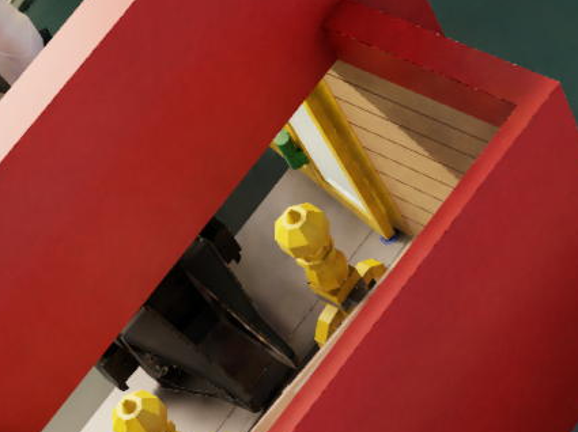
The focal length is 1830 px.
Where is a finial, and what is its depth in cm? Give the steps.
Pixel: (299, 223)
Endpoints: (285, 252), (323, 214)
Size in the image = √((323 - 285)² + (252 - 214)²) = 54 px
True size ≈ 2.7 cm
Distance from the camera = focal length × true size / size in the image = 1830 × 2.7 / 54 = 91.5 cm
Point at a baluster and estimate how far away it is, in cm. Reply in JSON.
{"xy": [343, 276], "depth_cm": 93.3}
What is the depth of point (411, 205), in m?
0.981
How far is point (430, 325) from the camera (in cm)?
78.7
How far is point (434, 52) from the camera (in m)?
0.816
